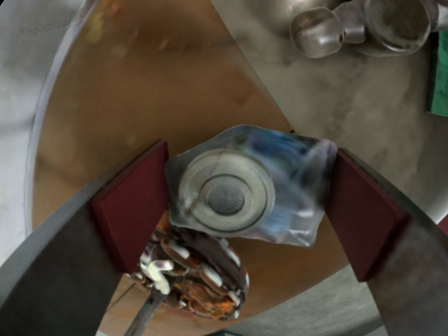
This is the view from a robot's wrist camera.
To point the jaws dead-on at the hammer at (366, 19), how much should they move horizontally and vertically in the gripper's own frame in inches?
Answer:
Correction is 2.4 inches to the right and 3.0 inches up.
